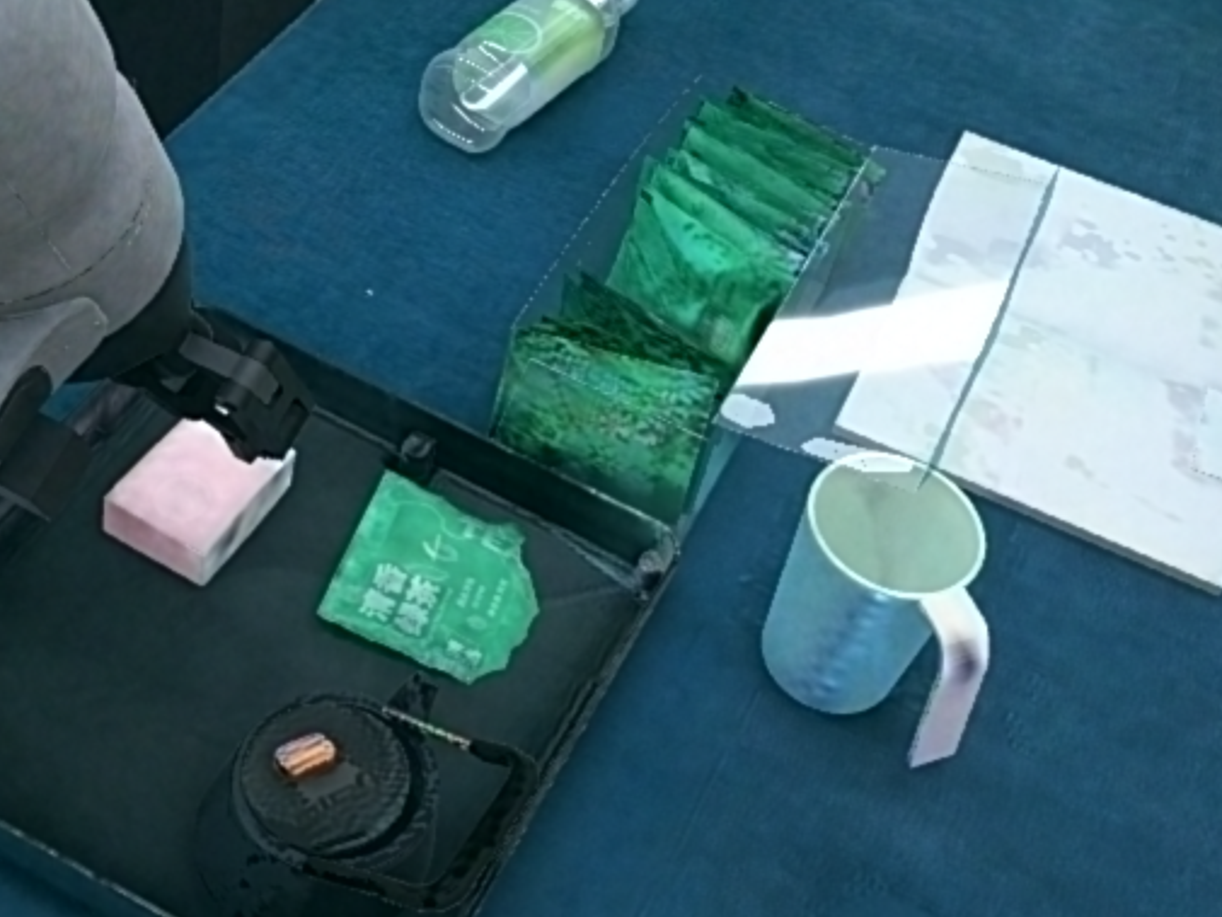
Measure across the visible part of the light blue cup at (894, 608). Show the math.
Real size ~ 9.7 cm
Endpoints: (783, 571), (986, 640)
Size in pixels = sqrt((986 - 783)**2 + (640 - 571)**2) = 214 px
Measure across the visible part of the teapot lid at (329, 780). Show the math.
Real size ~ 6.4 cm
Endpoints: (241, 780), (408, 780)
Size in pixels = 408 - 241 = 167 px
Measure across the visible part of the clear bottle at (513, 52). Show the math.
Real size ~ 5.9 cm
Endpoints: (489, 20), (550, 99)
Size in pixels = sqrt((550 - 489)**2 + (99 - 20)**2) = 100 px
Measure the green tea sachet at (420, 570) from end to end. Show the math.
Real size ~ 8.9 cm
Endpoints: (351, 539), (529, 621)
Size in pixels = sqrt((529 - 351)**2 + (621 - 539)**2) = 196 px
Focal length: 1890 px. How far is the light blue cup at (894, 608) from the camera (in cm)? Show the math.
Distance = focal length * real size / size in pixels = 1890 * 9.7 / 214 = 85.7 cm
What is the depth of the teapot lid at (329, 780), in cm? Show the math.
Distance = focal length * real size / size in pixels = 1890 * 6.4 / 167 = 72.4 cm
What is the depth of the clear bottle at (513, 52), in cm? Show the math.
Distance = focal length * real size / size in pixels = 1890 * 5.9 / 100 = 111.5 cm
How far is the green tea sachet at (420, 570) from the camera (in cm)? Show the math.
Distance = focal length * real size / size in pixels = 1890 * 8.9 / 196 = 85.8 cm
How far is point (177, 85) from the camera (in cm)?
133.0
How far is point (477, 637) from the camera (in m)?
0.847
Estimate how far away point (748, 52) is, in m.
1.227
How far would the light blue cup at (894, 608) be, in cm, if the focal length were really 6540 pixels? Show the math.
Distance = focal length * real size / size in pixels = 6540 * 9.7 / 214 = 296.4 cm
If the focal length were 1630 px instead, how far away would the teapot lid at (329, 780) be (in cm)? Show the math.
Distance = focal length * real size / size in pixels = 1630 * 6.4 / 167 = 62.5 cm
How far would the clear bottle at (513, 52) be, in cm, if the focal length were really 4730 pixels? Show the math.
Distance = focal length * real size / size in pixels = 4730 * 5.9 / 100 = 279.1 cm
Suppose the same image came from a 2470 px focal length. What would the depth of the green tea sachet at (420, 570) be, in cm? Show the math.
Distance = focal length * real size / size in pixels = 2470 * 8.9 / 196 = 112.2 cm
